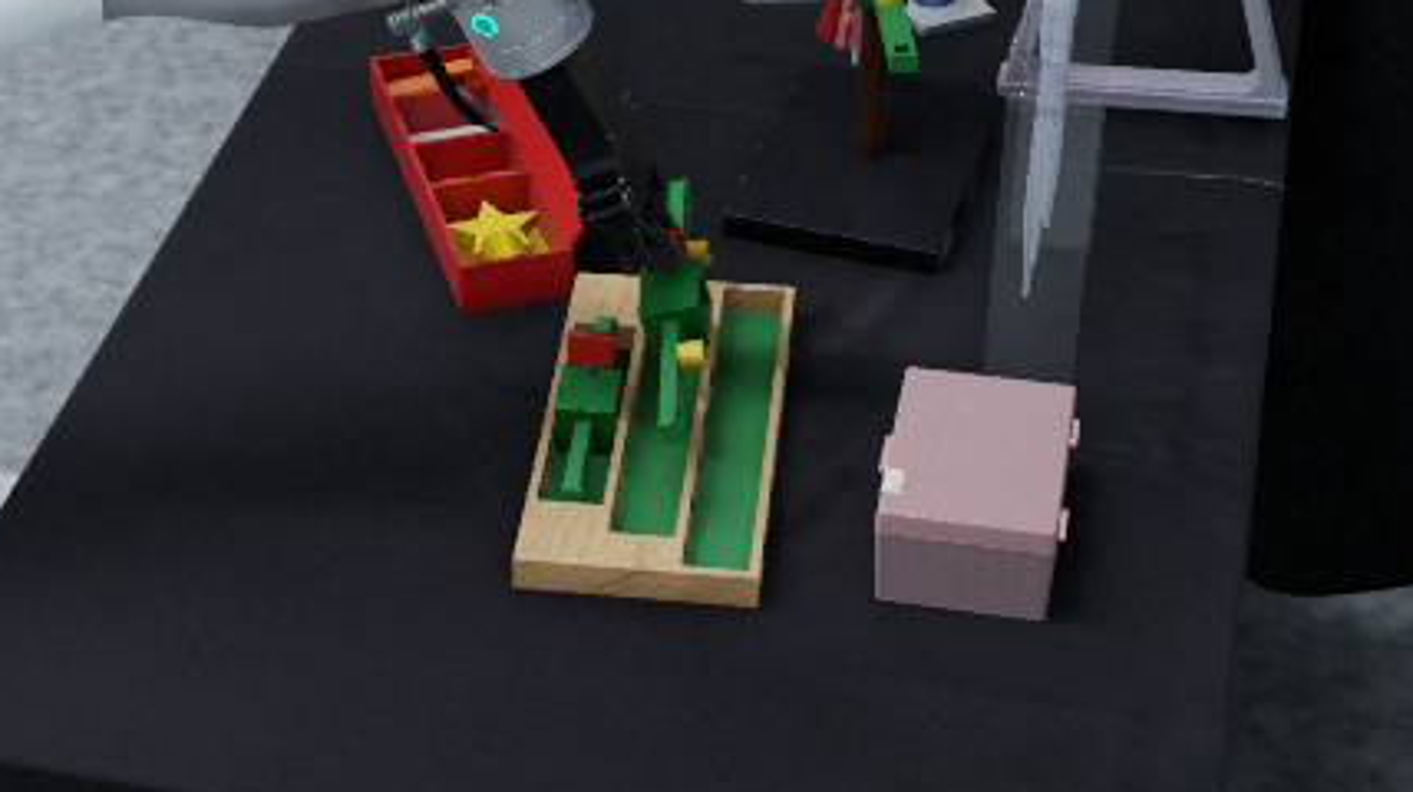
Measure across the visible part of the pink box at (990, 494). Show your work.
True span ≈ 8.3 cm
Edges: (882, 481), (1062, 504)
Apparent span = √((1062 - 882)² + (504 - 481)²) = 181 px
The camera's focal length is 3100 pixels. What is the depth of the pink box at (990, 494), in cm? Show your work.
Distance = focal length × true span / apparent span = 3100 × 8.3 / 181 = 142.2 cm
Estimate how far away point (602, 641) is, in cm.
144.1
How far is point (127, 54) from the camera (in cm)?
333.6
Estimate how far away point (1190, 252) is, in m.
1.682
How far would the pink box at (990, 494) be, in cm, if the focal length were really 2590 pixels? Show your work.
Distance = focal length × true span / apparent span = 2590 × 8.3 / 181 = 118.8 cm
